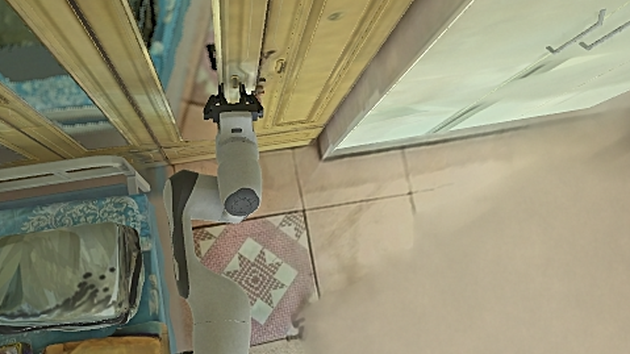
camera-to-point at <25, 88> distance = 44.0 in
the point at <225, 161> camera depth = 40.9 in
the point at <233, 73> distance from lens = 46.3 in
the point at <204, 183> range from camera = 41.9 in
